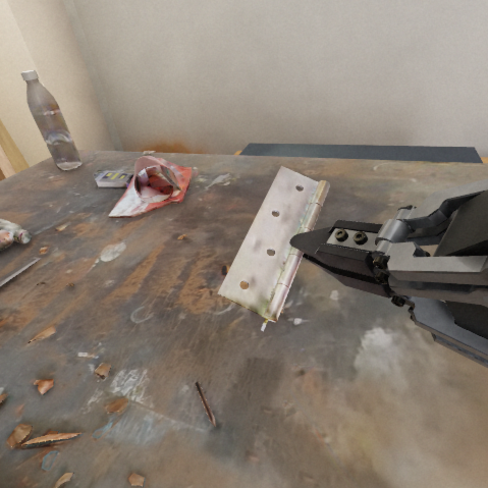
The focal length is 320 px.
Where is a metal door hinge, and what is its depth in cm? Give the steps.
Pixel: (295, 207)
Edges: (247, 232), (301, 259)
Span in the image = √((301 − 247)² + (259 − 232)²) = 60 px
Physical span ≈ 3.5 cm
Distance = focal length × physical span ÷ span in the image = 320 × 3.5 ÷ 60 = 18.7 cm
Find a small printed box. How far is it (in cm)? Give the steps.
Pixel: (104, 177)
Edges: (95, 179), (131, 179)
Span in the image = 131 − 95 = 36 px
Physical span ≈ 7.9 cm
Distance = focal length × physical span ÷ span in the image = 320 × 7.9 ÷ 36 = 70.2 cm
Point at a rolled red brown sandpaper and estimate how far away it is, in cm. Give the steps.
Pixel: (156, 194)
Edges: (134, 187), (170, 169)
Span in the image = √((170 − 134)² + (187 − 169)²) = 40 px
Physical span ≈ 8.0 cm
Distance = focal length × physical span ÷ span in the image = 320 × 8.0 ÷ 40 = 64.0 cm
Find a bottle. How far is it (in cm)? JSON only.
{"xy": [44, 119], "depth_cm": 74.2}
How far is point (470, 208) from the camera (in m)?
0.096
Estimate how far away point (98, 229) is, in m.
0.557
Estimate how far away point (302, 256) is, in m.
0.182
